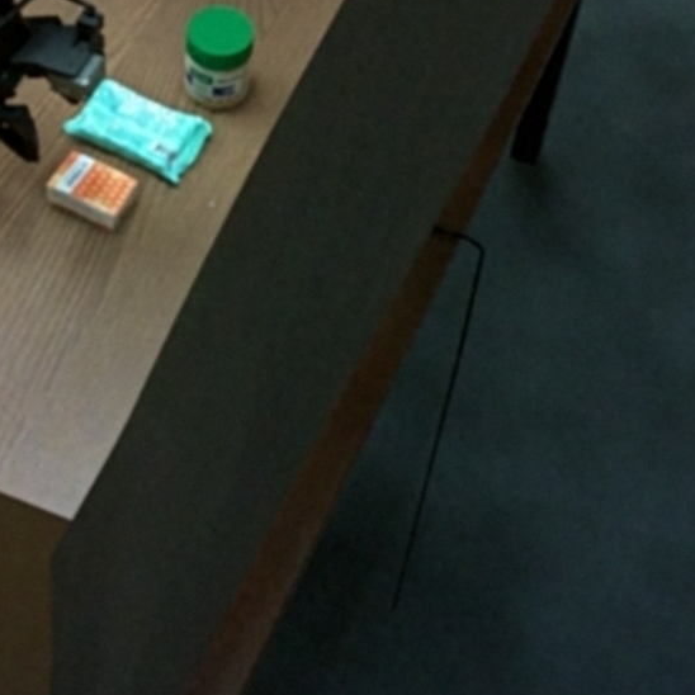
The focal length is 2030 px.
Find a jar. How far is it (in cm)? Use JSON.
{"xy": [223, 90], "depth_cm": 202.4}
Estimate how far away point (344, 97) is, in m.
1.175
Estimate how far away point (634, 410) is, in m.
2.754
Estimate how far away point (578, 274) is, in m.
2.889
